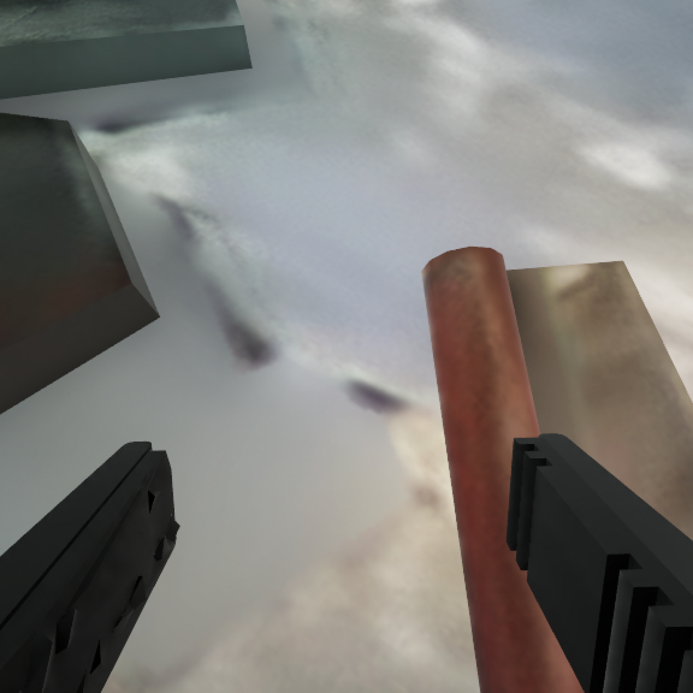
Along the gripper's own axes, the spot at pixel (100,36) is offset from the fingertips by 81 mm to the left, 96 mm up and 125 mm forward.
Lining my fingers up with the spot at pixel (537,616) takes a sideways move of 33 mm to the right.
To grasp the spot at pixel (504,427), the jaws have to slide right.
